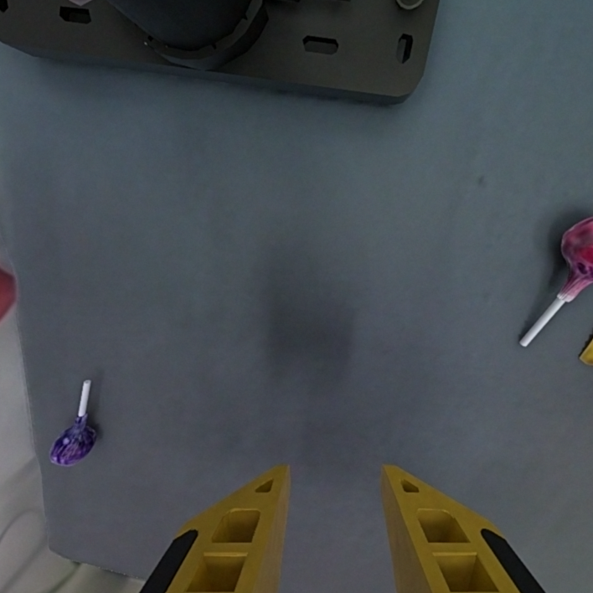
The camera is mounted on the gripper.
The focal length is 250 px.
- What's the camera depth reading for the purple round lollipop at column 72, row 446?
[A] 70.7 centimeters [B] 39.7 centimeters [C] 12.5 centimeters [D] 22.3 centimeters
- D
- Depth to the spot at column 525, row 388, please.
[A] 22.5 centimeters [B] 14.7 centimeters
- B
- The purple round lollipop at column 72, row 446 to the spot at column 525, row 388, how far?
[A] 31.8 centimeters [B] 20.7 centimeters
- A
